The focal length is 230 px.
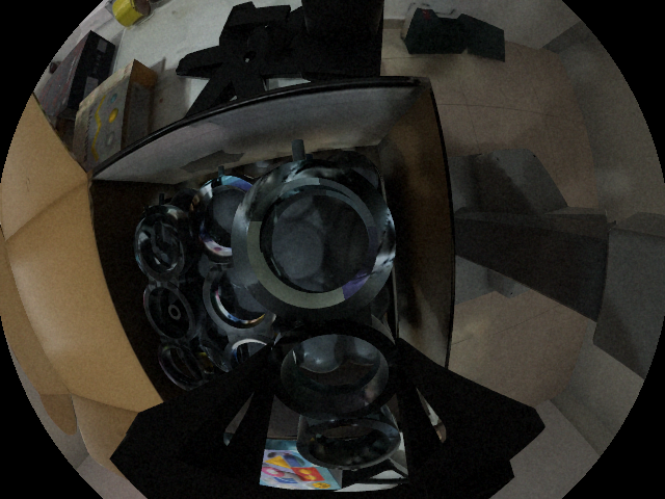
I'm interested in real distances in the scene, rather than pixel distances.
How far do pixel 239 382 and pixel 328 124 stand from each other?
0.169 m

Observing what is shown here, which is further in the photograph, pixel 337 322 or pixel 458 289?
pixel 458 289

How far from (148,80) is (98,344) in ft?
1.173

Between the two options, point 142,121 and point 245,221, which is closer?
point 245,221

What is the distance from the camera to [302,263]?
0.167 metres

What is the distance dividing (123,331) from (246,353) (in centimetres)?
12.6

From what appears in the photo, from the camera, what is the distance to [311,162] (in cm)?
7.5

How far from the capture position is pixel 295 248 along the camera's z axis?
0.542ft

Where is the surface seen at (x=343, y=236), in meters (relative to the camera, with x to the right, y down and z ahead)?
(0.008, -0.009, 0.163)

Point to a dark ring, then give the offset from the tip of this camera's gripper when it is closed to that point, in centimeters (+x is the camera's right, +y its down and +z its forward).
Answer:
(269, 217), offset (-2.6, -6.3, -1.7)

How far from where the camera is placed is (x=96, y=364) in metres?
0.138

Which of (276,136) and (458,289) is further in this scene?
(458,289)

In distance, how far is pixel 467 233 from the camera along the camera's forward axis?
55.4 centimetres

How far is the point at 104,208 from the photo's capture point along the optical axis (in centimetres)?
13.4

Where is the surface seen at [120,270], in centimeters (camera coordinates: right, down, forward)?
(-19.2, 1.9, 14.9)

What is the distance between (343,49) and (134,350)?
1.008ft

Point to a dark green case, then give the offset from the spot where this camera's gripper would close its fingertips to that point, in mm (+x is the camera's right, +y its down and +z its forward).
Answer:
[453, 35], offset (540, -1005, 521)

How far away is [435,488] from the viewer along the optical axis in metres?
0.040

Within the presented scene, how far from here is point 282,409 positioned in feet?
0.633
